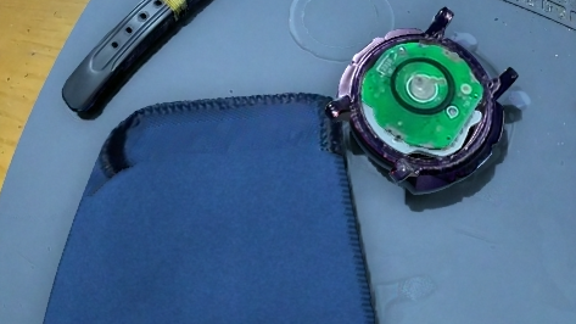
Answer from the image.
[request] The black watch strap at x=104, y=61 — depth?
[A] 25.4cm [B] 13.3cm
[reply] B
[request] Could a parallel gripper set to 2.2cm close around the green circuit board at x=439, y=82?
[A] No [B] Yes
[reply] A
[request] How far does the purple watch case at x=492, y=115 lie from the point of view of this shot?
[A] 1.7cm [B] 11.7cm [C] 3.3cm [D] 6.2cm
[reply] B
